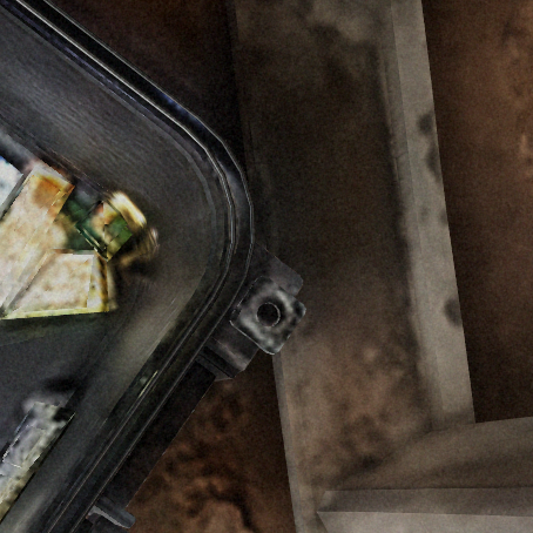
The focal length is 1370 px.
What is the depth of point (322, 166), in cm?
45.9
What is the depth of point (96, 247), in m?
0.471
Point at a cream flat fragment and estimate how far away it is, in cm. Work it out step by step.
Position in the image: (81, 289)
Endpoints: (49, 249), (54, 315)
Size in the image = √((54 − 49)² + (315 − 249)²) = 66 px
True size ≈ 2.3 cm
Distance from the camera = focal length × true size ÷ size in the image = 1370 × 2.3 ÷ 66 = 47.7 cm
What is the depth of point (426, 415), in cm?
46.1
